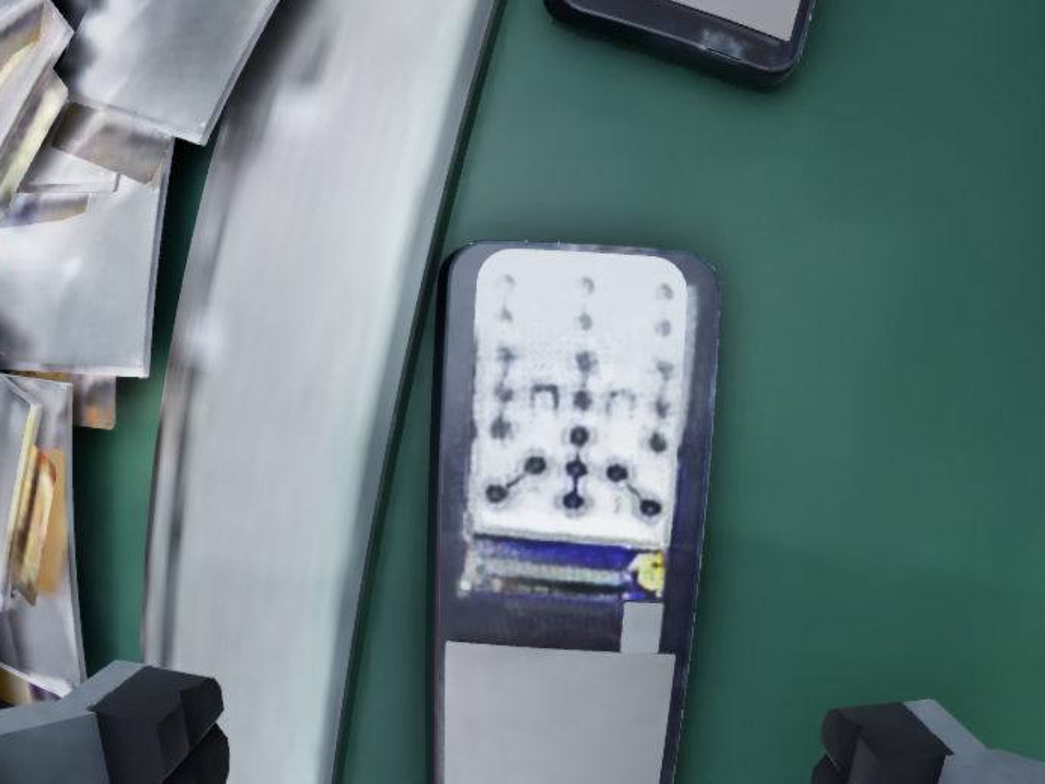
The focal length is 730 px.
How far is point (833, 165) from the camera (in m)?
0.130
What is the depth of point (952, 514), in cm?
13.6
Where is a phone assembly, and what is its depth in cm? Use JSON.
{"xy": [534, 427], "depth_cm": 12.6}
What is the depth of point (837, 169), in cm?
13.0
